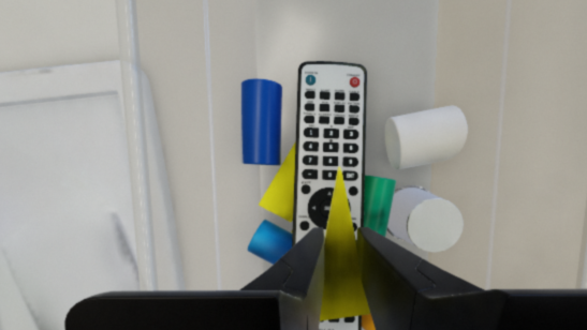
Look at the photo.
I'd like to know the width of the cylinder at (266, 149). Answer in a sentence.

For the cylinder at (266, 149), the width is 2.9 cm.

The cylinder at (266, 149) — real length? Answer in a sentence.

The longest measurement of the cylinder at (266, 149) is around 5.9 cm.

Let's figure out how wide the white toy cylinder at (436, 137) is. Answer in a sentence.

For the white toy cylinder at (436, 137), the width is 3.7 cm.

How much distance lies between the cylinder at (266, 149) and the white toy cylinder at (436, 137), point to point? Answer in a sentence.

The segment joining the cylinder at (266, 149) and the white toy cylinder at (436, 137) has a length of 11.8 cm.

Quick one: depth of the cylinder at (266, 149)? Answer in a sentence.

From the lens, the cylinder at (266, 149) is about 19.3 cm away.

